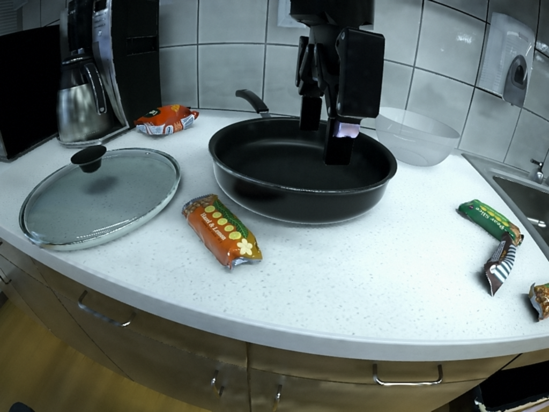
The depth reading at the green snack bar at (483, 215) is 323 millimeters.
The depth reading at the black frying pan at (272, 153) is 479 millimeters.
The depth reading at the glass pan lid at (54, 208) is 257 millimeters.
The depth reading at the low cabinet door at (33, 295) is 497 millimeters.
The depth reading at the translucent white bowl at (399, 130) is 448 millimeters.
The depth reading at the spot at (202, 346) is 325 millimeters.
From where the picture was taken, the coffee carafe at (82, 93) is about 446 millimeters away.
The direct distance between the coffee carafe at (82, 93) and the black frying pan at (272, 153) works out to 458 millimeters.
